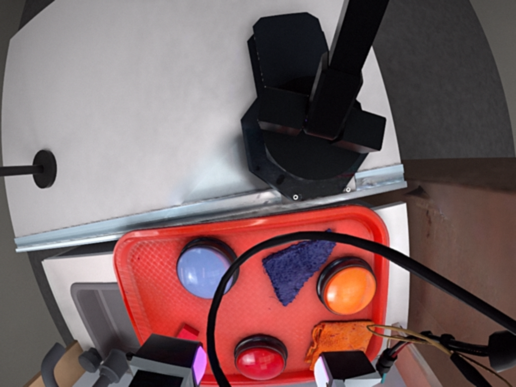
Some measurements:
Exercise: find the lateral displacement from the fingertips to the orange button @ x=343, y=285. -> 10.0 cm right.
If the jaws kept going straight ahead, would they pass within 2 cm of the dark blue folded cloth @ x=293, y=264? (yes/no) -> No.
How deep is the red button @ x=268, y=349 relative to the fingertips, in the gripper's pointing direction? -> Approx. 15.9 cm.
fingertips to the surface at x=153, y=238, forward component along the approach axis only? -> Approx. 18.3 cm.
From the camera, how far is the dark blue folded cloth @ x=293, y=264? -> Approx. 29.4 cm.
